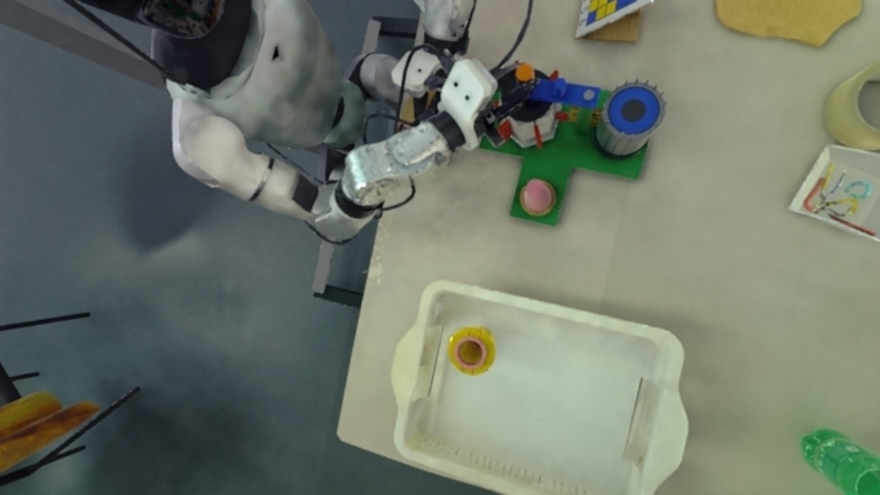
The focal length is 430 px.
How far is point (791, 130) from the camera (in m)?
0.61
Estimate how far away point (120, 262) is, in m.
1.92
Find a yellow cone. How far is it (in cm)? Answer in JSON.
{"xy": [470, 360], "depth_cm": 59.2}
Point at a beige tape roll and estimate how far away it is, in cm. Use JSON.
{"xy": [862, 139], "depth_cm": 56.5}
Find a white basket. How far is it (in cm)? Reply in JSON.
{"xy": [544, 408], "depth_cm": 64.8}
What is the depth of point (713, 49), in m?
0.64
